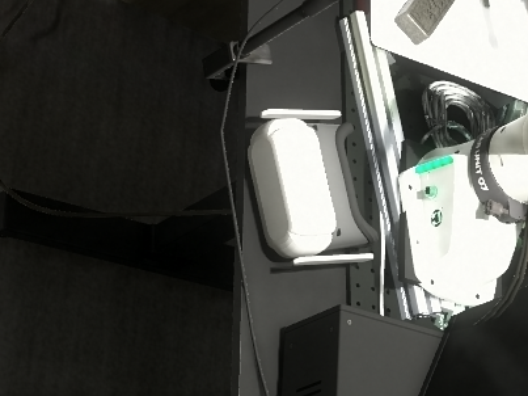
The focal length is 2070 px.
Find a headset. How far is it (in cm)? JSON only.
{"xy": [301, 224], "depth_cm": 261.6}
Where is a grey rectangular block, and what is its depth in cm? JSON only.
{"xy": [431, 0], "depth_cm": 293.1}
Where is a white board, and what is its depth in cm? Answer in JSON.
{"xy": [484, 21], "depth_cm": 302.9}
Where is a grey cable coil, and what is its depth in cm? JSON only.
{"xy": [485, 117], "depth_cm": 300.2}
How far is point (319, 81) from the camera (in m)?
2.843
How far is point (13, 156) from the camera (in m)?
3.362
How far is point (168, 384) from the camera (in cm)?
340.0
